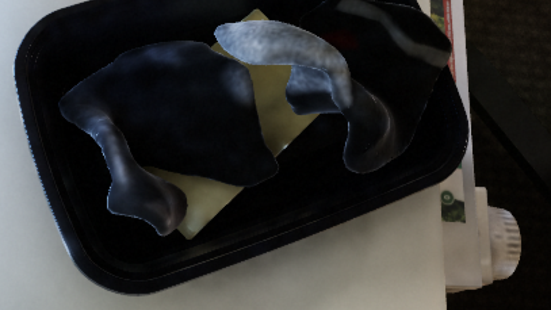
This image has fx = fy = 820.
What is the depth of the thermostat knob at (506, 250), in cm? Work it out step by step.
Physical size: about 5.6 cm
Opposite edges: (503, 208), (508, 277)
Size in pixels = sqrt((508 - 503)^2 + (277 - 208)^2) = 69 px
Depth = focal length * physical size / size in pixels = 820 * 5.6 / 69 = 66.6 cm
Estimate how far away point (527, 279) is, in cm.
131.3
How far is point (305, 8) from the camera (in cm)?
49.5
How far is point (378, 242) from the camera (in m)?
0.456
